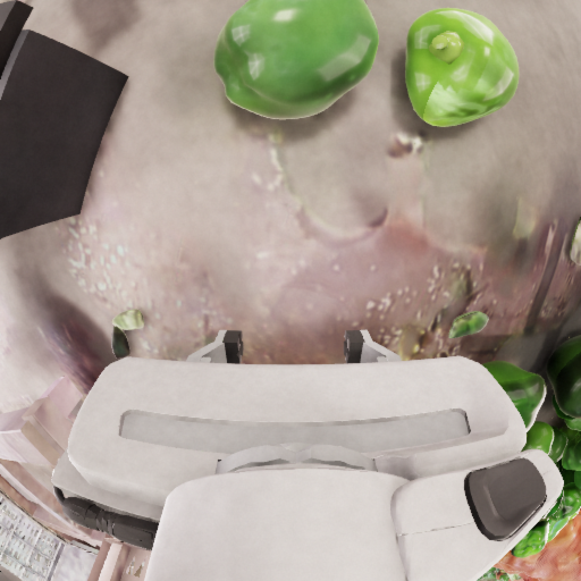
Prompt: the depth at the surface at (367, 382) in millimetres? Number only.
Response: 119

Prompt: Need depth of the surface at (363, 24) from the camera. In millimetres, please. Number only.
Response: 111

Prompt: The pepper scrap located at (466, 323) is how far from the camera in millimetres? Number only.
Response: 254

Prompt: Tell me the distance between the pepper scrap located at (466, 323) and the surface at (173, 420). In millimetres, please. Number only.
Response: 276

